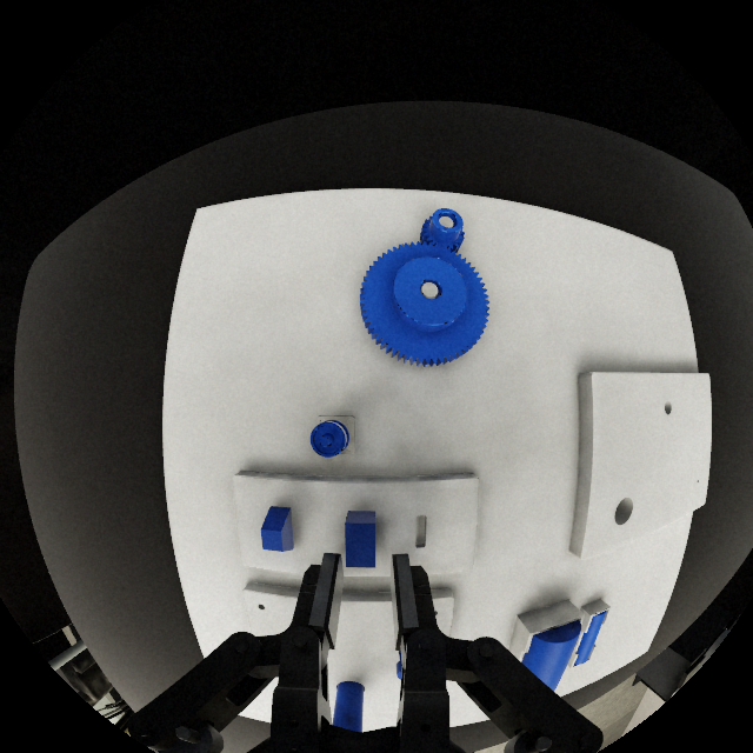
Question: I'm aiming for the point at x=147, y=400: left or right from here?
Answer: Left.

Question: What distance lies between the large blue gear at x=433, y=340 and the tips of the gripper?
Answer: 10.8 cm.

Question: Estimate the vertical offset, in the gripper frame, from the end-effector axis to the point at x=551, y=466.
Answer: Up 2.5 cm.

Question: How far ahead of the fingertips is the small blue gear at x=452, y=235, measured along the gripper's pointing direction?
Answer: 6.9 cm.

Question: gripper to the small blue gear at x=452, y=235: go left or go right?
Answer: Right.

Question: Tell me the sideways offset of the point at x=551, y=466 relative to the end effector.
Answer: Right 9.7 cm.

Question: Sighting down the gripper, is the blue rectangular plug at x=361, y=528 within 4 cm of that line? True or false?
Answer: True.

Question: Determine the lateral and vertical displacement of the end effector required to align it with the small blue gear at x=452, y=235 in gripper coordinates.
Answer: Right 4.1 cm, up 13.8 cm.

